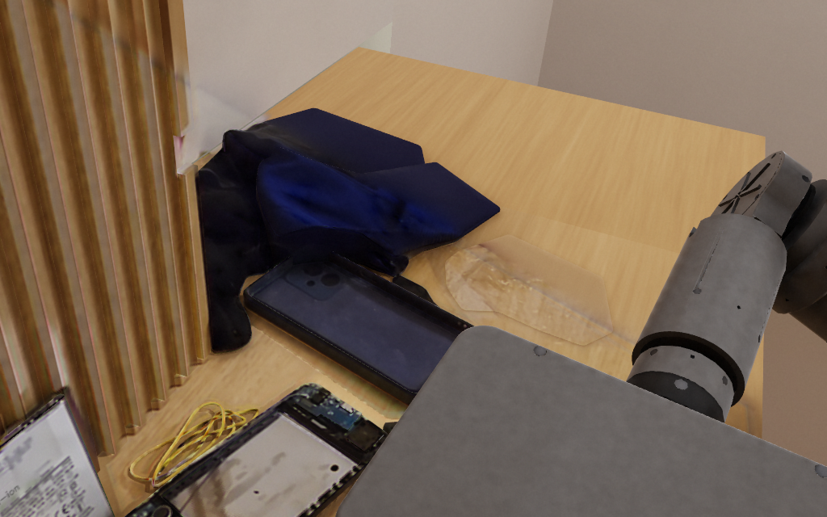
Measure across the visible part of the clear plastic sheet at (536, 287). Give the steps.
Real size ≈ 12.9 cm
Edges: (447, 260), (608, 309)
Size in pixels = √((608 − 447)² + (309 − 260)²) = 168 px
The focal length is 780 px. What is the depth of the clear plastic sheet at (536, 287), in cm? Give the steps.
Distance from the camera = focal length × real size ÷ size in pixels = 780 × 12.9 ÷ 168 = 59.9 cm
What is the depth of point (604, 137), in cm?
83.9
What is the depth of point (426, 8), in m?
1.221
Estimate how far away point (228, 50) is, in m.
0.721
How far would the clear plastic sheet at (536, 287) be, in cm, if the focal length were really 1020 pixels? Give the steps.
Distance from the camera = focal length × real size ÷ size in pixels = 1020 × 12.9 ÷ 168 = 78.3 cm
